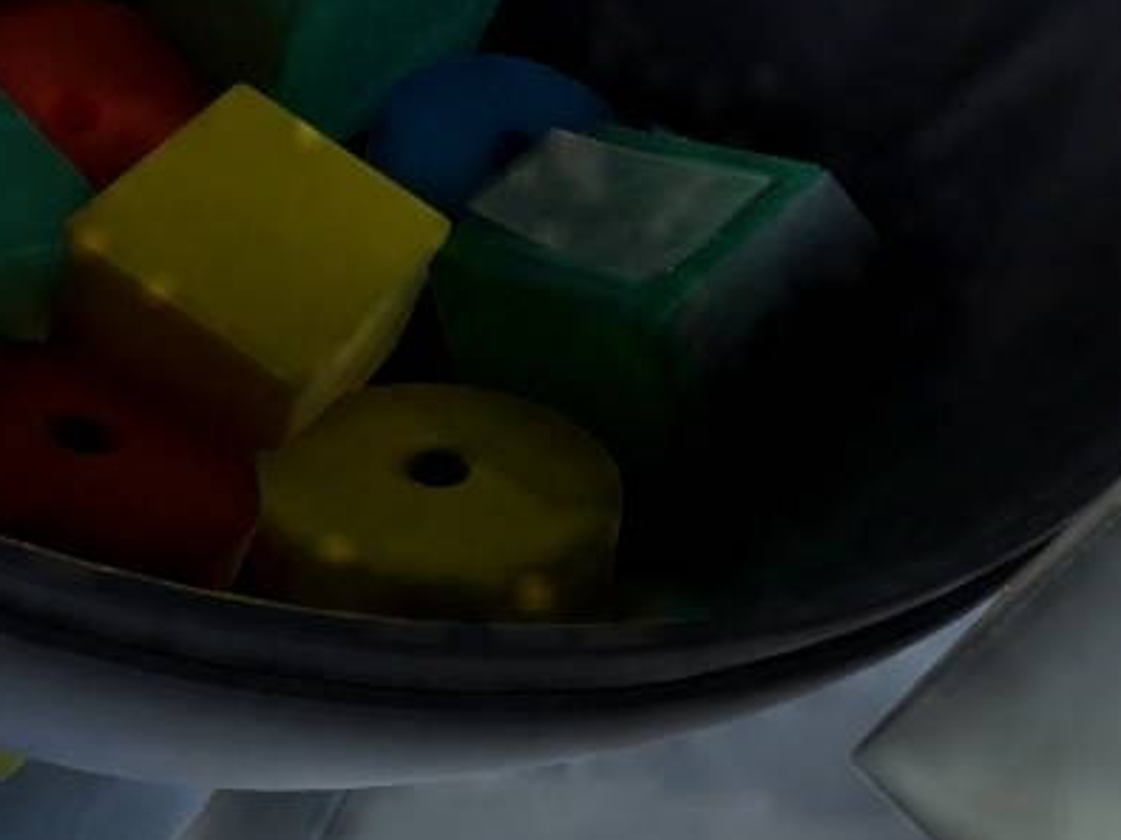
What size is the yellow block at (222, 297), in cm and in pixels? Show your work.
Actual size ≈ 3.1 cm
Edges: (160, 391), (327, 139)
Apparent size = sqrt((327 - 160)^2 + (391 - 139)^2) = 302 px
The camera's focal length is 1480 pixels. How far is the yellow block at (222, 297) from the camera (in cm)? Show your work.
Distance = focal length * actual size / apparent size = 1480 * 3.1 / 302 = 15.2 cm
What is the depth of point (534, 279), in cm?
14.3
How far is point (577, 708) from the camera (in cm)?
8.4
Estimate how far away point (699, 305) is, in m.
0.138
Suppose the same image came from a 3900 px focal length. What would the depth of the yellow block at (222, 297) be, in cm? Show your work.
Distance = focal length * actual size / apparent size = 3900 * 3.1 / 302 = 40.0 cm
